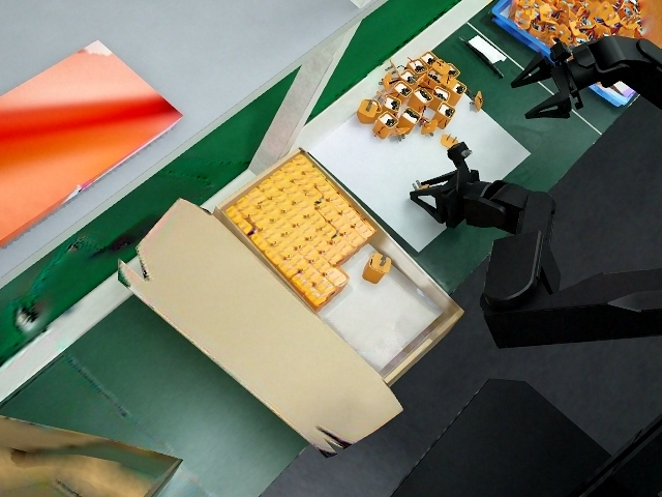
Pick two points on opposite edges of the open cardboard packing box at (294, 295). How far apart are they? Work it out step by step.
True span: about 40.2 cm
Opposite edges: (204, 208), (389, 387)
Apparent span = sqrt((389 - 204)^2 + (387 - 208)^2) = 257 px
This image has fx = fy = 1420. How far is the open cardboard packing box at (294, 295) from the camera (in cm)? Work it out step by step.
Distance from the camera = focal length * true span / apparent span = 1420 * 40.2 / 257 = 222.1 cm
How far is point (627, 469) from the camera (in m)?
2.470
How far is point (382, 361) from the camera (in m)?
2.226
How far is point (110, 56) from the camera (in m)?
1.807
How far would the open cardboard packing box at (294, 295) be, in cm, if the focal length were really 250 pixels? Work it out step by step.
Distance from the camera = focal length * true span / apparent span = 250 * 40.2 / 257 = 39.1 cm
